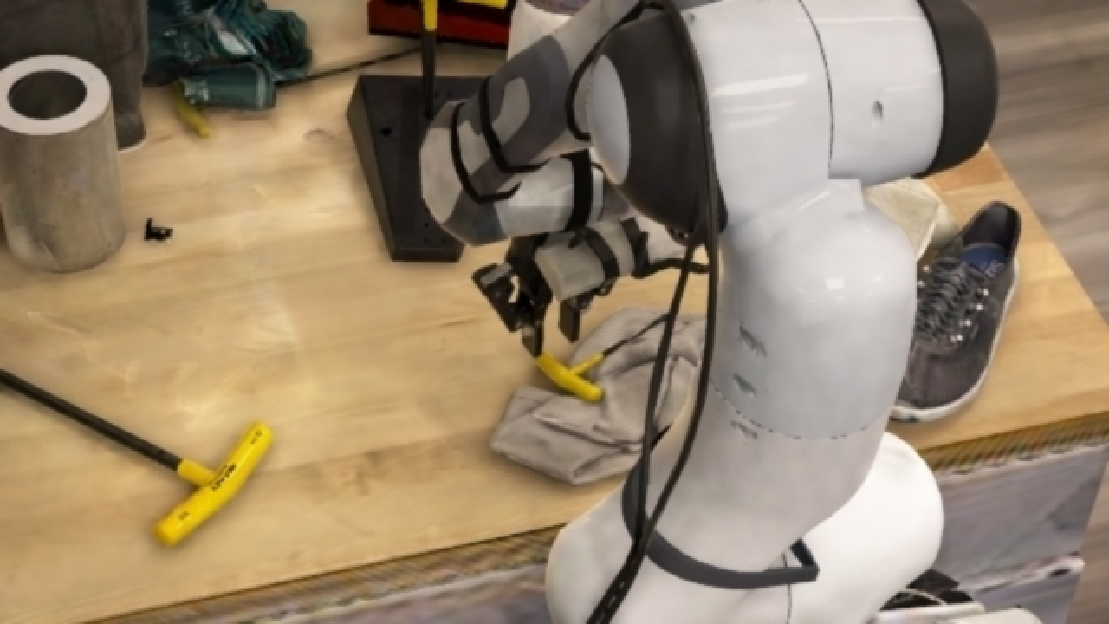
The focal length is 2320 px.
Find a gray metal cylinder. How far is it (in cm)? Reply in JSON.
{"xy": [37, 125], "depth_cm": 184.3}
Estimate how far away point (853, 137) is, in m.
1.183
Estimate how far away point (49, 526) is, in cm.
175.1
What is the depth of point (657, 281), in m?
1.965
